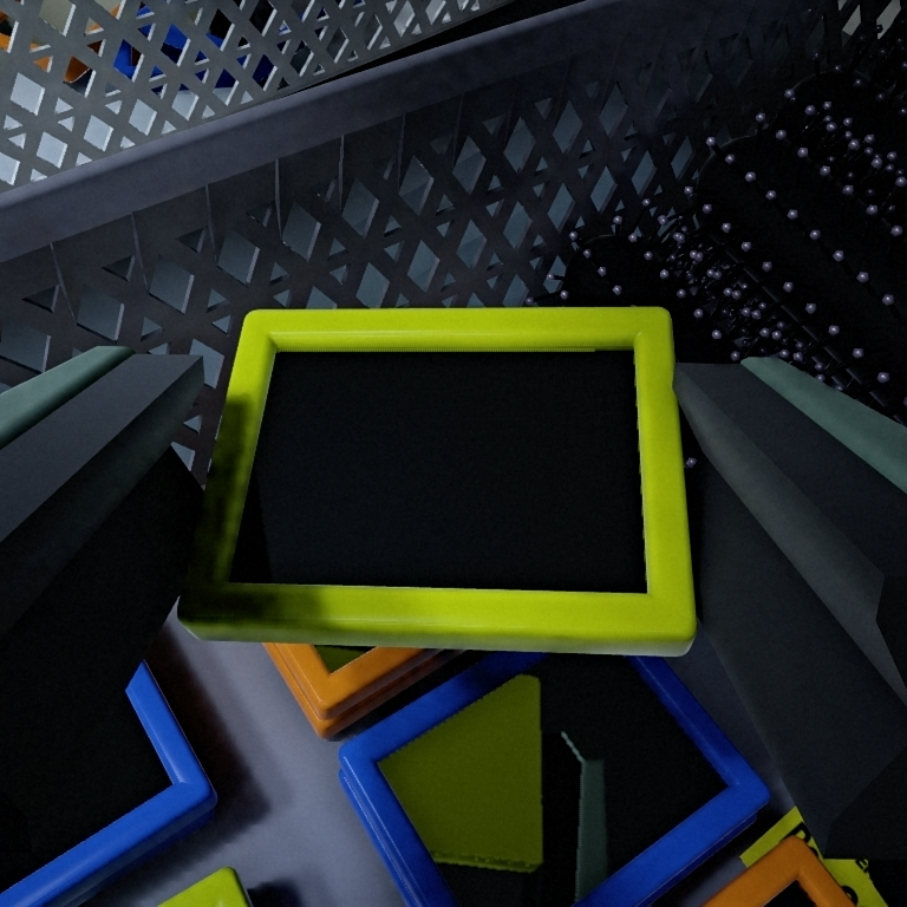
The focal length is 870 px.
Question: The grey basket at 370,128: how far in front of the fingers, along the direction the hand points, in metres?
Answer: 0.058 m ahead.

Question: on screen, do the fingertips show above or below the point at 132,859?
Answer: The fingertips appear above the point at 132,859 in the image.

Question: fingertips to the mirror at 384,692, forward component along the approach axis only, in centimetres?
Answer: It's 2.3 cm.

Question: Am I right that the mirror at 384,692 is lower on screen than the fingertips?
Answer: Yes.

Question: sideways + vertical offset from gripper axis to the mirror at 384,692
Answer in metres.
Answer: Shift 0.009 m left and 0.053 m down.

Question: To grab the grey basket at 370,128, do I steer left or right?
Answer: Easy: left.

